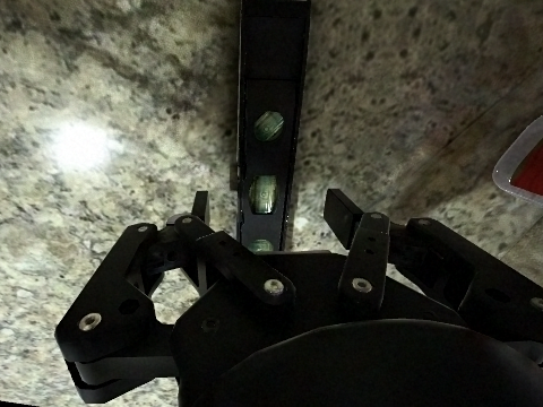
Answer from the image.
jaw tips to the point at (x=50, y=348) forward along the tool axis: 2.4 centimetres
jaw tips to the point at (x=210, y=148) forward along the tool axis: 2.5 centimetres
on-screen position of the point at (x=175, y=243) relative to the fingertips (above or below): below
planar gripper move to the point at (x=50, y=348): 20.6 centimetres to the left and 17.3 centimetres down
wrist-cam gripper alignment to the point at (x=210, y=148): 3.6 centimetres to the left and 2.8 centimetres up
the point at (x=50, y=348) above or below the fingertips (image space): below
